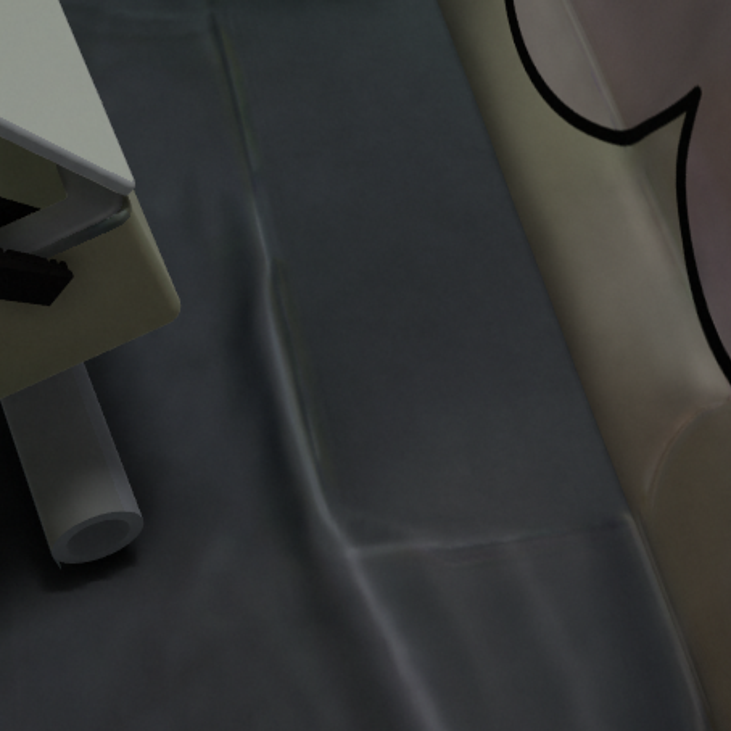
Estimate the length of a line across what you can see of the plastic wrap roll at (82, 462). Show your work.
Physical span ≈ 3.9 cm
Opposite edges: (27, 484), (116, 450)
Span in pixels = √((116 − 27)² + (484 − 450)²) = 95 px
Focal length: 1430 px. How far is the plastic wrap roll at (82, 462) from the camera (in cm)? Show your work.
Depth = focal length × physical span ÷ span in pixels = 1430 × 3.9 ÷ 95 = 58.7 cm
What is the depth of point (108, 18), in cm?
81.3
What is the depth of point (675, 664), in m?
0.613
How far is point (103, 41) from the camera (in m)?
0.802
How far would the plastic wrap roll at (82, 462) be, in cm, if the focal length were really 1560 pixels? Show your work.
Depth = focal length × physical span ÷ span in pixels = 1560 × 3.9 ÷ 95 = 64.0 cm
